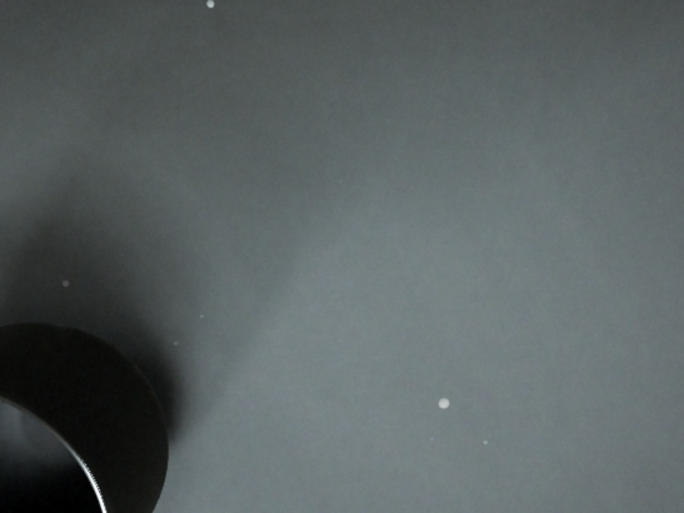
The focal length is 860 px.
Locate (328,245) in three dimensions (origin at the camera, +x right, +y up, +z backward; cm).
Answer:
(-0.3, 0.2, -17.8)

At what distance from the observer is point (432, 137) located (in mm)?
173

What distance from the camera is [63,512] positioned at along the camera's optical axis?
0.604 feet

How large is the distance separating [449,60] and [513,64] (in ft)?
0.04

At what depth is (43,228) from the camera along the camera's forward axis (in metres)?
0.18

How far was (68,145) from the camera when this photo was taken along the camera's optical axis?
0.581ft

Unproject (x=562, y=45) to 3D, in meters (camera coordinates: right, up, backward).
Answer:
(0.043, 0.041, -0.169)

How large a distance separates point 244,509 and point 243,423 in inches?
0.80

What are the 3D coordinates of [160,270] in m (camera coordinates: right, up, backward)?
(-0.038, -0.003, -0.181)

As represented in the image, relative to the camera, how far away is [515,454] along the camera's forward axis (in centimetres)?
18.4

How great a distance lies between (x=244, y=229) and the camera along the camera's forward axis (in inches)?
7.02

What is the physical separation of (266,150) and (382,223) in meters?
0.03

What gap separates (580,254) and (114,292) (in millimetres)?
98

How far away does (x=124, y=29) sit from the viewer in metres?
0.17

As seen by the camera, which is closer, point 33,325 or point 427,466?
point 33,325

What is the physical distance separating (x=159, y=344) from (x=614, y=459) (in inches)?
3.98

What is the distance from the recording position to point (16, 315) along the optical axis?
0.18m

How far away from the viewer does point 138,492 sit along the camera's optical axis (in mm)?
147

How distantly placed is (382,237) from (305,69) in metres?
0.04
